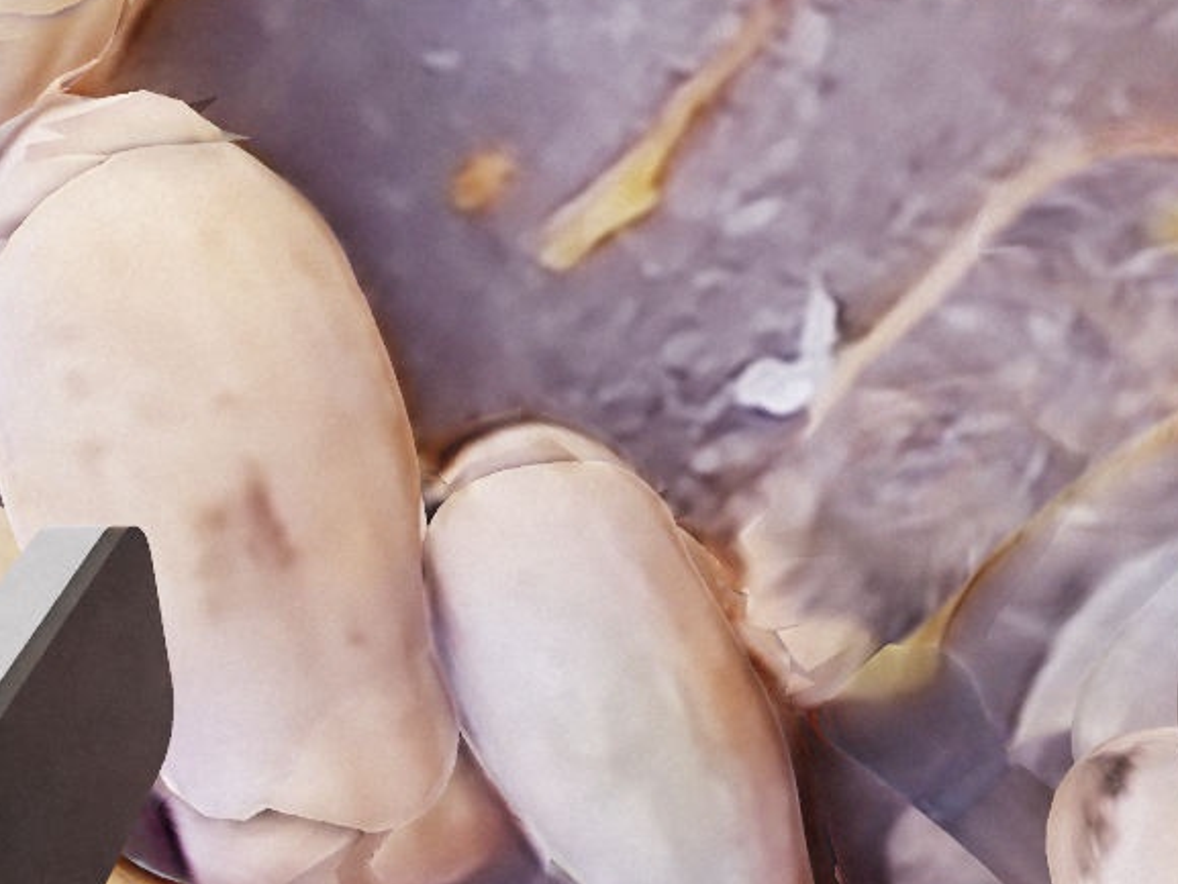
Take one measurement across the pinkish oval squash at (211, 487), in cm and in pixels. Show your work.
True size ≈ 25.7 cm
Edge pixels: (128, 151), (293, 814)
Size in the image = sqrt((293 - 128)^2 + (814 - 151)^2) = 683 px
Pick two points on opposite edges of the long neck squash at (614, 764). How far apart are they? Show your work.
True size ≈ 11.1 cm
Edge pixels: (518, 816), (763, 685)
Size in the image = sqrt((763 - 518)^2 + (816 - 685)^2) = 278 px
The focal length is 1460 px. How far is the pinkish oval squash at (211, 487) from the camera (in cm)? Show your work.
Depth = focal length * true size / size in the image = 1460 * 25.7 / 683 = 54.9 cm
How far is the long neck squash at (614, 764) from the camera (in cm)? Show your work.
Depth = focal length * true size / size in the image = 1460 * 11.1 / 278 = 58.3 cm
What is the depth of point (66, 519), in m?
0.523
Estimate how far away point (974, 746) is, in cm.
57.7
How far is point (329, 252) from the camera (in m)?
0.572
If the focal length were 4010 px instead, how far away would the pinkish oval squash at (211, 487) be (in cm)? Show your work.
Depth = focal length * true size / size in the image = 4010 * 25.7 / 683 = 150.9 cm
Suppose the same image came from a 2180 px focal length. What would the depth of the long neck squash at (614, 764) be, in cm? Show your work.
Depth = focal length * true size / size in the image = 2180 * 11.1 / 278 = 87.0 cm
